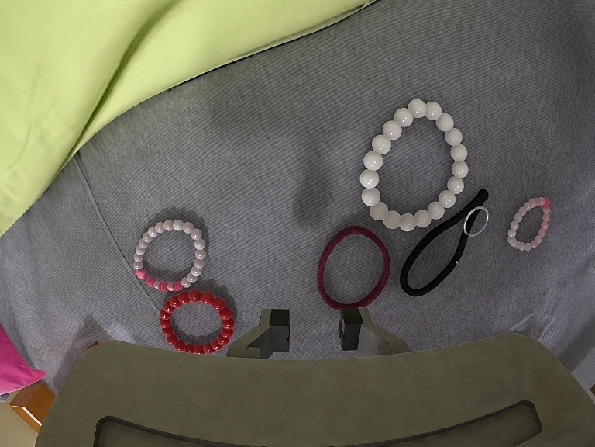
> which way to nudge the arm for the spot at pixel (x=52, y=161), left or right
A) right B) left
B
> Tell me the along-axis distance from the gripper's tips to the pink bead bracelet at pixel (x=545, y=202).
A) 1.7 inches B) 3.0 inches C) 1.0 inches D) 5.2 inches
C
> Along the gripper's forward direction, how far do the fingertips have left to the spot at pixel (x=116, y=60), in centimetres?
0.8 centimetres
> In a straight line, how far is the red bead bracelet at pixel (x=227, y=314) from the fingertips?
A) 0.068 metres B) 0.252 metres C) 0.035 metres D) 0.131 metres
A
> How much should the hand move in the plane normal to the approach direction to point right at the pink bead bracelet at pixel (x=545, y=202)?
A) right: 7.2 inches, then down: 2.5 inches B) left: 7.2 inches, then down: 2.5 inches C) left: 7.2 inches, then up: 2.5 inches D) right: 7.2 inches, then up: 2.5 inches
D
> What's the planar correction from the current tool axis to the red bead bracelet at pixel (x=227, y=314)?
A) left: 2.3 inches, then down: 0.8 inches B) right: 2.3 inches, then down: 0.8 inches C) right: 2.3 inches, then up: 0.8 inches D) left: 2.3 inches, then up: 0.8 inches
A
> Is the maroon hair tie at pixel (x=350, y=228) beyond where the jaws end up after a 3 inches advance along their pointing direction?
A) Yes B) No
B
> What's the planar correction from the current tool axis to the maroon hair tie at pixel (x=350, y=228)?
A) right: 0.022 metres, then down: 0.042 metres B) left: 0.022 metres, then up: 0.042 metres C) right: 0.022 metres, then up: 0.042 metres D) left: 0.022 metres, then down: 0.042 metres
C
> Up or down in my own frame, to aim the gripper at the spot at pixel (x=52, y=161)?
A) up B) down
A
